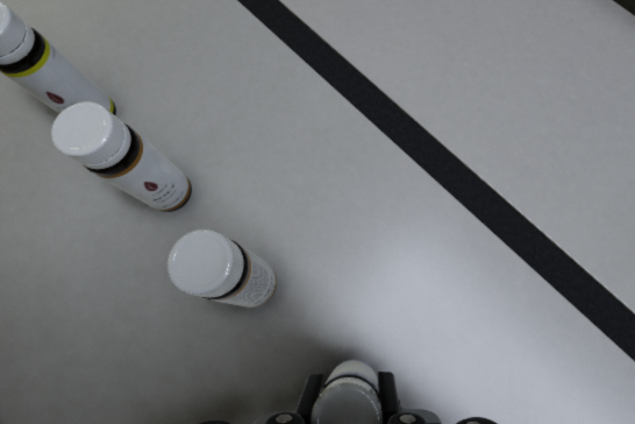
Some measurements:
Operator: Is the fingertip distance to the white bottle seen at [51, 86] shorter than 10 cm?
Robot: No
